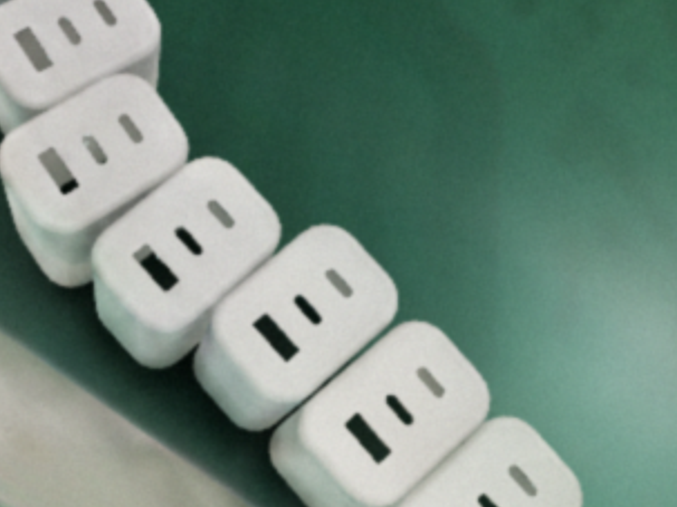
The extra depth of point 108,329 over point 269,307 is 4cm.
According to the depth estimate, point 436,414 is 24cm from the camera.
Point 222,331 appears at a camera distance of 24cm.
